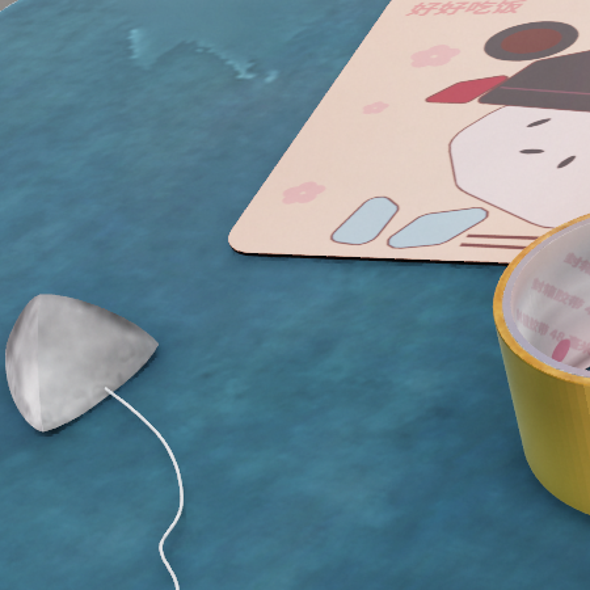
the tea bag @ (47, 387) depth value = 60.4 centimetres
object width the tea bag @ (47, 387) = 4.6 centimetres
